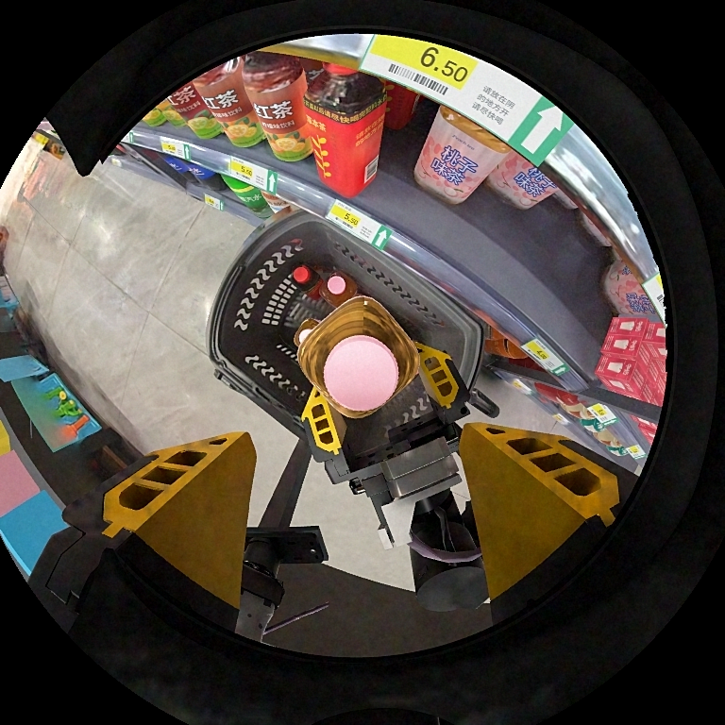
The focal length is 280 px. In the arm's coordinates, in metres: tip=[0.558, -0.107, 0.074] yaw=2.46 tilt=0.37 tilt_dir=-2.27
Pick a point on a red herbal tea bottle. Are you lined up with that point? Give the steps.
Red herbal tea bottle: pixel (336, 106)
Where the gripper would land: (354, 405)
Error right in the picture ≈ -0.006 m
Error up in the picture ≈ 0.230 m
Picture right, in the arm's axes = (cos(yaw), sin(yaw)) = (cos(2.46), sin(2.46)) = (-0.777, 0.630)
Picture up, in the arm's axes = (-sin(yaw), cos(yaw)) = (-0.630, -0.777)
Move = error right × picture right + error up × picture up = -0.006 × (-0.777, 0.630) + 0.230 × (-0.630, -0.777) = (-0.140, -0.182) m
Goal = tip + move = (0.558, -0.107) + (-0.140, -0.182) = (0.418, -0.289) m
Distance to move = √((-0.140)² + (-0.182)²) = 0.230 m
Lined up (within 0.02 m)? 0.230 ≥ 0.02, so no
